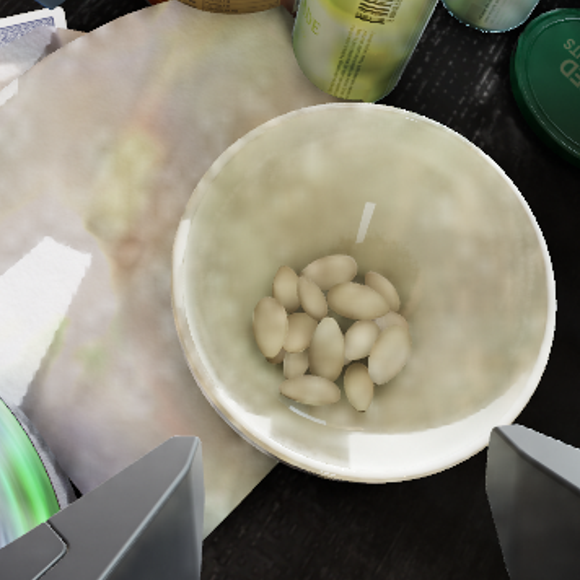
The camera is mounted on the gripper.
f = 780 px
The span of the bowl at column 468, row 227 from edge to edge is 4.5 in.
